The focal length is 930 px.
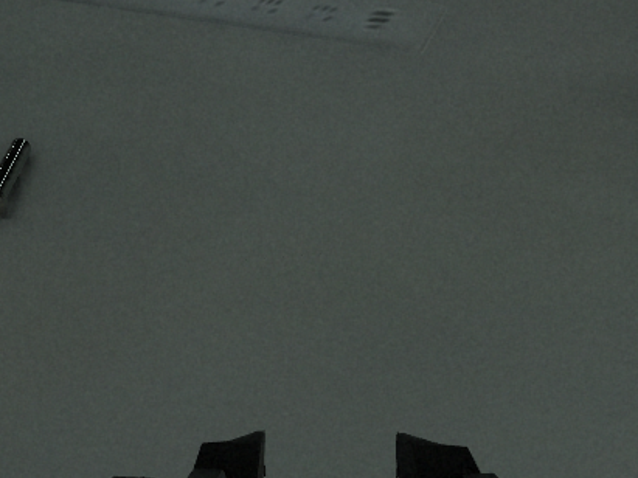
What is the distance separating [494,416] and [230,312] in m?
0.133

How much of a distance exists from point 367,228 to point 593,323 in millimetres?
125

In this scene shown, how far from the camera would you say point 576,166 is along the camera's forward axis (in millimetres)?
523

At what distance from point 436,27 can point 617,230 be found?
0.232m

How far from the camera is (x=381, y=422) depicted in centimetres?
39.1

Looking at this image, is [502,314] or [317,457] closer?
[317,457]

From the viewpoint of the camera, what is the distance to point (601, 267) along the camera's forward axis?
460mm

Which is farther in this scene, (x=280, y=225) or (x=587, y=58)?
(x=587, y=58)

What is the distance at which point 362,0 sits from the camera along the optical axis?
26.69 inches

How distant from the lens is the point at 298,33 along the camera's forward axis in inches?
25.41

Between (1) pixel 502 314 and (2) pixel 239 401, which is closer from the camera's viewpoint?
(2) pixel 239 401

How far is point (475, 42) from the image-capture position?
0.633 m

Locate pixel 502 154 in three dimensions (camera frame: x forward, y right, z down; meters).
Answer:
(0.534, 0.105, -0.048)

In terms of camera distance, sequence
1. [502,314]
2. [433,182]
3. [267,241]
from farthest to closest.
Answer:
[433,182], [267,241], [502,314]

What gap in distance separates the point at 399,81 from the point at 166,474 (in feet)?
1.044

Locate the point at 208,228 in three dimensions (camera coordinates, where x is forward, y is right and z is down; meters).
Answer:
(0.491, -0.058, -0.005)

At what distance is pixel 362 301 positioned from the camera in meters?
0.446

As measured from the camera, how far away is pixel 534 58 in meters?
0.615

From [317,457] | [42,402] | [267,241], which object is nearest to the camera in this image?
[317,457]

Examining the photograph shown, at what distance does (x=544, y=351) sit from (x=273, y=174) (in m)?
0.187

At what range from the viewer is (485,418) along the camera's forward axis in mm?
391

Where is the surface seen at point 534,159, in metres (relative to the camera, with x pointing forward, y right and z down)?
(0.530, 0.122, -0.045)

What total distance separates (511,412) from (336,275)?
0.373 ft
